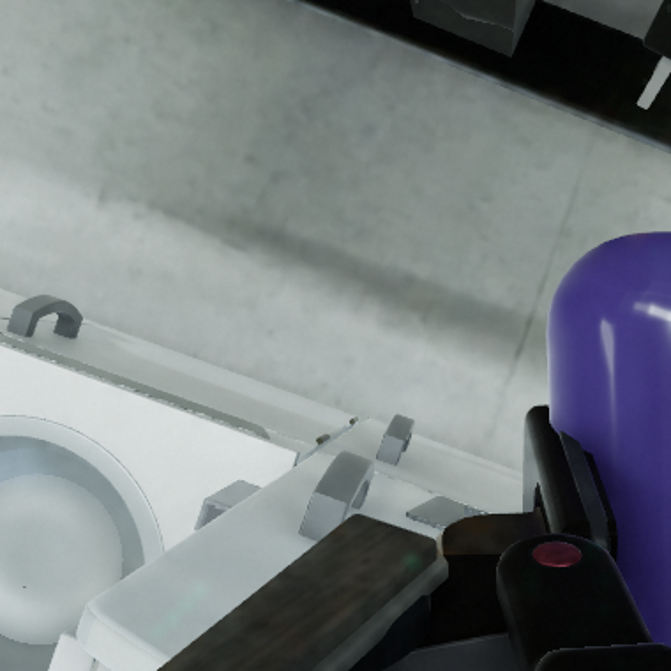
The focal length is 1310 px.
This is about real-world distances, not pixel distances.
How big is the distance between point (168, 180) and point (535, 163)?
0.31 m

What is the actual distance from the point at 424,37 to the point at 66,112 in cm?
31.6

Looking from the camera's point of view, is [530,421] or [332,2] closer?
[530,421]

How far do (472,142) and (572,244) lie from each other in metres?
0.12

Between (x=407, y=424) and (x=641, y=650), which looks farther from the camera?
(x=407, y=424)

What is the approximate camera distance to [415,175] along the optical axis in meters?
1.11

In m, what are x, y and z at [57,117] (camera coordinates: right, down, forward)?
(-0.240, -0.188, 1.147)

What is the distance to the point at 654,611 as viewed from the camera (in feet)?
0.49

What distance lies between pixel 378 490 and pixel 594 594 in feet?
1.76

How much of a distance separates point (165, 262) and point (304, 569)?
3.370 feet

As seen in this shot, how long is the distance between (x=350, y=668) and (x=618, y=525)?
5.1cm

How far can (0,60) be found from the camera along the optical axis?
115.2 centimetres

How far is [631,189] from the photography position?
109.6cm

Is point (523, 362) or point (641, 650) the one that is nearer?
point (641, 650)

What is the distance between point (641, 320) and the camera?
15.2 cm

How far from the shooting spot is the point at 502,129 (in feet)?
3.63

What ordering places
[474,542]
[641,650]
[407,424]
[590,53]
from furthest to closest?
[590,53]
[407,424]
[474,542]
[641,650]

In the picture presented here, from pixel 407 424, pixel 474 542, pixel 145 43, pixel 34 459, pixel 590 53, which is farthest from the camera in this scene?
pixel 145 43

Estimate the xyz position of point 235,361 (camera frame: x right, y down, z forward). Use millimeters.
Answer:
(-85, 22, 1128)

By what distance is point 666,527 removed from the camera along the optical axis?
0.15m

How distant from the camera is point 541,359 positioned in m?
1.10

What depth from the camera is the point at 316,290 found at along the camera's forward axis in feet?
3.68

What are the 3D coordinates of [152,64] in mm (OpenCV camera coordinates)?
(-157, -233, 1139)
